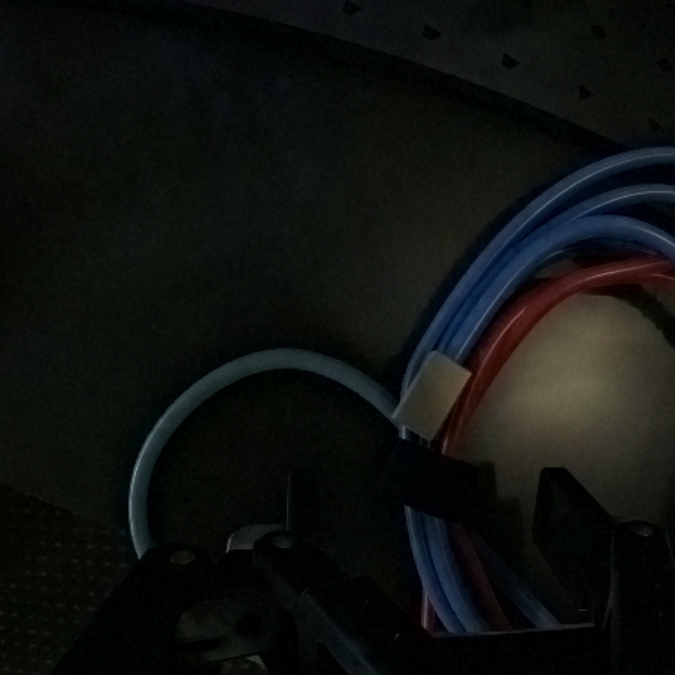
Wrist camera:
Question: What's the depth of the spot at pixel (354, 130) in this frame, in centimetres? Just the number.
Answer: 19.5

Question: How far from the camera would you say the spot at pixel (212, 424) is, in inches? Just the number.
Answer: 7.3

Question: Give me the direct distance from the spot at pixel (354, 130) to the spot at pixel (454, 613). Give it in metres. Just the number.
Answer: 0.144

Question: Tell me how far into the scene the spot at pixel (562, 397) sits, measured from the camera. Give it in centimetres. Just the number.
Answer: 19.2

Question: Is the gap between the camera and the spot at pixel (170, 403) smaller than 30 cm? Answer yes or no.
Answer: Yes.

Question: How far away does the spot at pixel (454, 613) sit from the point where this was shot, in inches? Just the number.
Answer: 6.5

